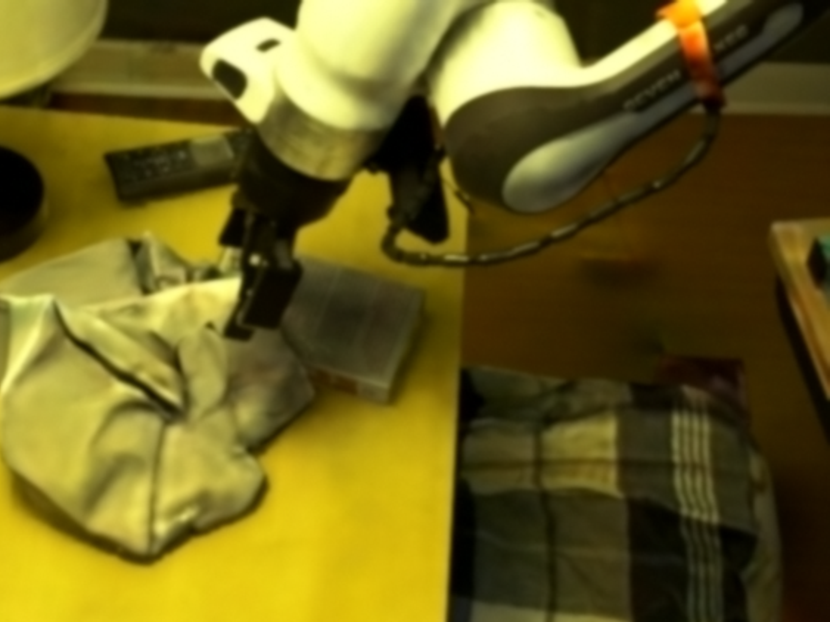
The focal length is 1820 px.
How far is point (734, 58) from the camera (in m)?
1.105
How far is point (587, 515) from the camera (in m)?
1.833
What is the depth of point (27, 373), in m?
1.329
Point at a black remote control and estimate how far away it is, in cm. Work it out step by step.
Location: (174, 170)
Endpoints: (178, 141), (187, 192)
Size in pixels = sqrt((187 - 178)**2 + (192 - 141)**2) = 52 px
True size ~ 4.6 cm
Distance = focal length * true size / size in pixels = 1820 * 4.6 / 52 = 161.0 cm
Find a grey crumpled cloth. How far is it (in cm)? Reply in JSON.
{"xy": [118, 473], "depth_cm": 134.1}
